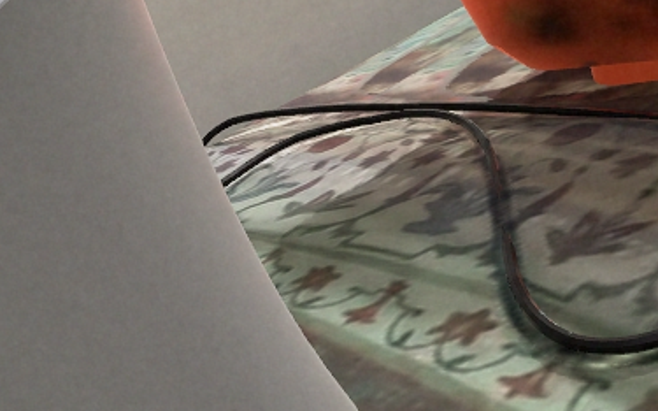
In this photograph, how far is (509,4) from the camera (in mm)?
429

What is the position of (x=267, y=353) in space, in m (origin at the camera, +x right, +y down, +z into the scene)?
(-0.007, 0.016, 0.109)

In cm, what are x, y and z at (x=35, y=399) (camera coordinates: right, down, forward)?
(-2.6, 1.7, 8.9)

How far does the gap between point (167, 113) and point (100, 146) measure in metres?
0.01

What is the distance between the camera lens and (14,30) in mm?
79

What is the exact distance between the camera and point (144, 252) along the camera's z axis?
9.3 centimetres

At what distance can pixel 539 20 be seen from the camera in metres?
0.42

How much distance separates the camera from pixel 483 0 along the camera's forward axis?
0.44 m

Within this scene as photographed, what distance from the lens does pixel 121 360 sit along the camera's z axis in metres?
0.09

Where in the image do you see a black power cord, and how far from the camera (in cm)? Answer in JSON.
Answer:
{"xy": [406, 109], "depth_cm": 52.6}

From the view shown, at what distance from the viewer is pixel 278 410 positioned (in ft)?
0.36

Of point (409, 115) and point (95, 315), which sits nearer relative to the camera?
point (95, 315)

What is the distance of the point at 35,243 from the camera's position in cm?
8.4

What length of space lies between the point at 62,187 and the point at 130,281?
0.01m

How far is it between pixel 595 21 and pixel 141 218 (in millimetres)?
345
